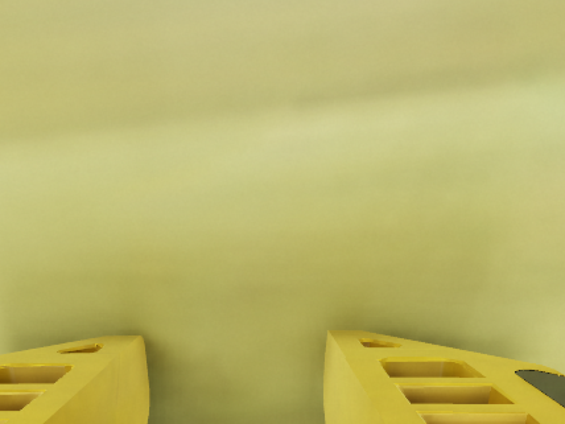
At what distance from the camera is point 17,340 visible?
4.72 inches

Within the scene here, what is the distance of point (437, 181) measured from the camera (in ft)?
0.325

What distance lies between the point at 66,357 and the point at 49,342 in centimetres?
2.0

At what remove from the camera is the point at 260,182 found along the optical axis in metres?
0.099

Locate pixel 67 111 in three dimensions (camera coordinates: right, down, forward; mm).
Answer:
(-26, -12, 92)

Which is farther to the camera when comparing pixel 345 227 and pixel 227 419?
pixel 227 419

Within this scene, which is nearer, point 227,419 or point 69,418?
point 69,418

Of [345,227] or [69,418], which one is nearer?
[69,418]

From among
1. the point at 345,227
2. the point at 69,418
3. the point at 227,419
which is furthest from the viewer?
the point at 227,419

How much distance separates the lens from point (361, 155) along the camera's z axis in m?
0.096

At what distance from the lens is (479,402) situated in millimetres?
87

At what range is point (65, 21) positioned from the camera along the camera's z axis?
85 millimetres

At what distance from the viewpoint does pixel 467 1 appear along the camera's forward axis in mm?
84

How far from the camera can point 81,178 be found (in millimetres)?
99

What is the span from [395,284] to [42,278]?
0.051m

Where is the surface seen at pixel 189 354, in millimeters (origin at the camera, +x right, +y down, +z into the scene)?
(-15, 23, 122)

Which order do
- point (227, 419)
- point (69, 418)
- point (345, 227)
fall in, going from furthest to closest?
point (227, 419) > point (345, 227) > point (69, 418)

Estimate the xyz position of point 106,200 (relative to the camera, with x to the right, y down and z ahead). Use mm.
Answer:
(-23, -2, 101)

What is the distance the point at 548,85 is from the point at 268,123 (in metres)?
0.033

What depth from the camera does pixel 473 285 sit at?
4.39 inches

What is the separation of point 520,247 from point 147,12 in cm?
5.9

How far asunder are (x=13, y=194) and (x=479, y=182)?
0.061 metres
